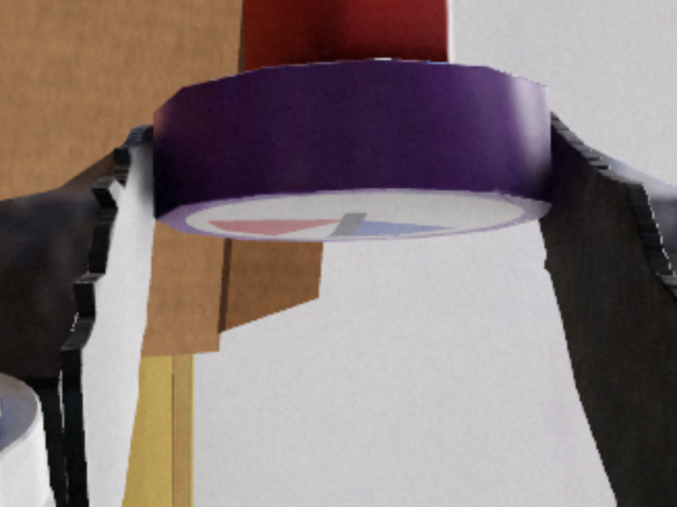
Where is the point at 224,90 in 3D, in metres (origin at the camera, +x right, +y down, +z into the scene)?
(-0.010, -0.014, 0.111)

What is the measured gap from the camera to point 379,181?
0.106 metres

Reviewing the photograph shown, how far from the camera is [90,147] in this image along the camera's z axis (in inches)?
10.77

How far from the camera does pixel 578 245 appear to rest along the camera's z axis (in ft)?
0.367

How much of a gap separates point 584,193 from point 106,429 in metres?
0.046

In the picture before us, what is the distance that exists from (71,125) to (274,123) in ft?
0.561

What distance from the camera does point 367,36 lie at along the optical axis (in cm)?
11.7

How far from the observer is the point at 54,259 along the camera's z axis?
9.0 centimetres

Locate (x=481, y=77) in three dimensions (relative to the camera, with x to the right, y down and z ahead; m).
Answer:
(0.012, -0.015, 0.110)

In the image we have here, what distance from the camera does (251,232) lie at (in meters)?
0.134

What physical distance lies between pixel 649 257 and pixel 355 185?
0.085ft

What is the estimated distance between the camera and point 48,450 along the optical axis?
0.079 metres

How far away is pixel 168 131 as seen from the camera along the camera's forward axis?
118 mm

